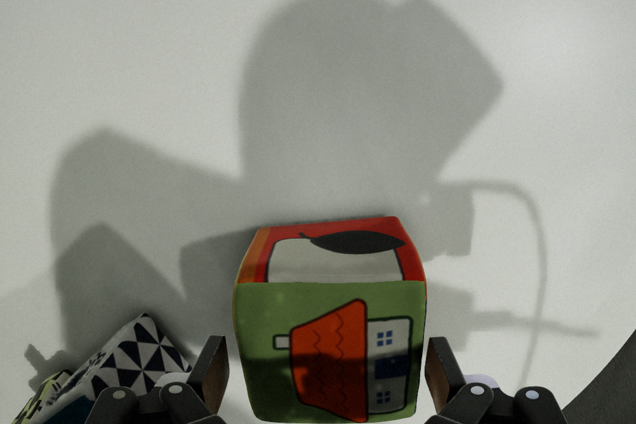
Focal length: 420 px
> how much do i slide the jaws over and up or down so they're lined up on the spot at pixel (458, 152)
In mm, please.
71 to the right / 79 up
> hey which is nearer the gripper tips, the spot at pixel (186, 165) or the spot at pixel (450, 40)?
spot at pixel (186, 165)
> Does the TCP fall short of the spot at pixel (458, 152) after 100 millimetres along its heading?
No.
